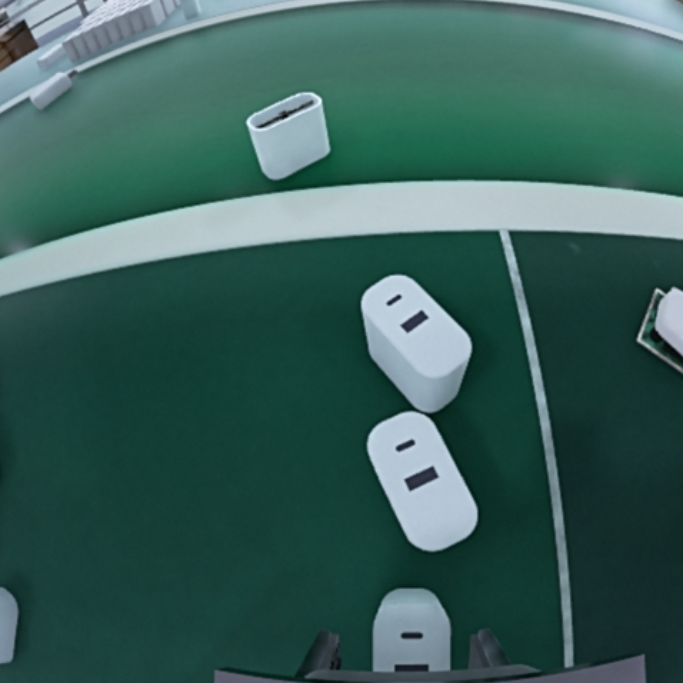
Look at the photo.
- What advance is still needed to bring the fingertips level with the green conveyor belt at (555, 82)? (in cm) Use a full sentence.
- To be level with the green conveyor belt at (555, 82), the gripper must still advance 13.9 cm.
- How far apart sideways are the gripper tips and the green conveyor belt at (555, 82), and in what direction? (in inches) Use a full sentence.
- The side-to-side move that centers the gripper on the green conveyor belt at (555, 82) is 5.5 in to the right.
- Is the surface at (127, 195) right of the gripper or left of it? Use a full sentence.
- To grasp the surface at (127, 195), the jaws have to slide left.
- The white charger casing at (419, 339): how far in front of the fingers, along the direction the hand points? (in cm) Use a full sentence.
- The along-axis distance from the fingertips to the white charger casing at (419, 339) works out to 2.9 cm.
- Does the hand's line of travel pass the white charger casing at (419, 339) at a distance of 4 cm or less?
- no
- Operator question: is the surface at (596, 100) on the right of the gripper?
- yes
